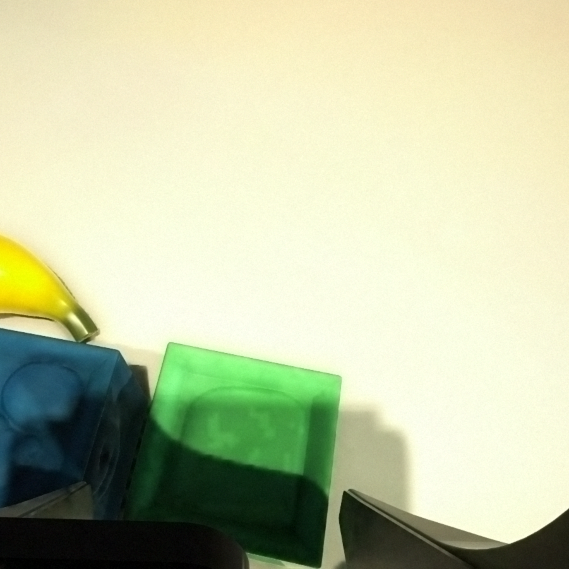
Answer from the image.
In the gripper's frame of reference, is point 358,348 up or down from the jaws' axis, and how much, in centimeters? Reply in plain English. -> The gripper's vertical error to point 358,348, expressed in its own frame, is 1.7 centimeters down.
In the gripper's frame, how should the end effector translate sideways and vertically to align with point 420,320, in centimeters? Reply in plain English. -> The sideways and vertical offset from the gripper's axis to point 420,320 is 8.2 centimeters to the right and 1.1 centimeters down.
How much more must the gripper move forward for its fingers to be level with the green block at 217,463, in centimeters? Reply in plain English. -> The forward offset of the green block at 217,463 from the gripper's fingertips along the gripper's axis is 1.3 centimeters.
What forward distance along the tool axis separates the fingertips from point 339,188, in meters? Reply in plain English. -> The approach depth from the fingertips to point 339,188 is about 0.153 meters.
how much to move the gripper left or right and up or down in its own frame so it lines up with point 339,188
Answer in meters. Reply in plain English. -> To line the gripper up with point 339,188 in its own frame, it should move 0.053 meters to the right and 0.026 meters up.
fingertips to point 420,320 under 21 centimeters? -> yes
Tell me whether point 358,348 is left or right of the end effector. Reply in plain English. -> To line up with point 358,348, the gripper must shift right.
